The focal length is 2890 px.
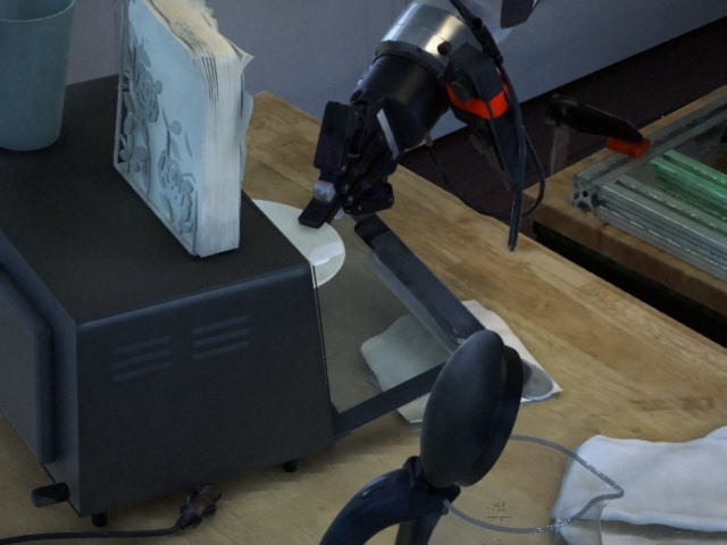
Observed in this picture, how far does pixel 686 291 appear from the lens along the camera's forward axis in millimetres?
2784

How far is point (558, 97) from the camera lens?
292.1cm

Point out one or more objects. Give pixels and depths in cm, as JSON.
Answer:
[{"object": "napkin holder", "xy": [185, 210], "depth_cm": 224.7}, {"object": "glass kettle", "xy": [468, 437], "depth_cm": 194.0}]

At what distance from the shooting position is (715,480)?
2.364m

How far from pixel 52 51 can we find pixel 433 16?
1.200ft

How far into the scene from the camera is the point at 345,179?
245.8cm

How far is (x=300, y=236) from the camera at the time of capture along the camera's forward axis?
2.447 m

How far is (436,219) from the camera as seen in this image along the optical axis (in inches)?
106.91

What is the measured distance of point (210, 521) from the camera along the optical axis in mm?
2303

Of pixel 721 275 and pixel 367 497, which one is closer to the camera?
pixel 367 497

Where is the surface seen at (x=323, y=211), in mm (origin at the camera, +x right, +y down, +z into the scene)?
(-34, -52, 2451)

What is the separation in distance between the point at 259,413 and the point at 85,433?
0.502 feet

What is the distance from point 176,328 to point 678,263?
0.728 metres

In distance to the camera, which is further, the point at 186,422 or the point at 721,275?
the point at 721,275

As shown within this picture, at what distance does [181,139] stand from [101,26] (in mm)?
1875

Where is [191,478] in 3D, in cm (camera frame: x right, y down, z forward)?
(-13.7, 16.4, 229.6)

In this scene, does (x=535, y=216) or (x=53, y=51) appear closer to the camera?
(x=53, y=51)

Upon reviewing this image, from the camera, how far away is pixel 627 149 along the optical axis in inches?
113.53
